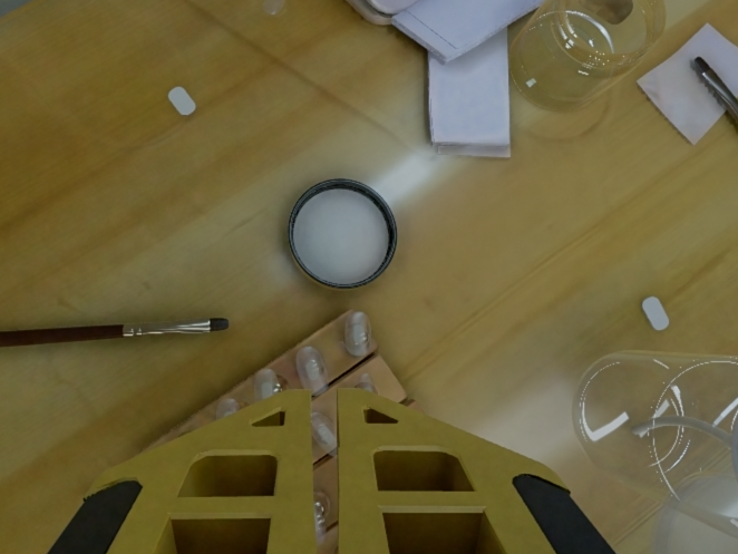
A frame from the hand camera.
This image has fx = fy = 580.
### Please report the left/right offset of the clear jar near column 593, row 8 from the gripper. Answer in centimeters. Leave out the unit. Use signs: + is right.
13.1

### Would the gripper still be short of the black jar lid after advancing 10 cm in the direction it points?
Yes.

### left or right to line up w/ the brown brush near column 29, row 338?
left

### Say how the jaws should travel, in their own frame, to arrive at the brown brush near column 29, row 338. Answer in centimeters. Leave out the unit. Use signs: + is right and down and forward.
(-12.5, 9.2, 12.4)

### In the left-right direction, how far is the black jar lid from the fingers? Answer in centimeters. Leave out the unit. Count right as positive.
1.8

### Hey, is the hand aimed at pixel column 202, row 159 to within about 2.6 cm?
No.

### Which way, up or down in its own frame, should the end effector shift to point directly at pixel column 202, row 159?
down

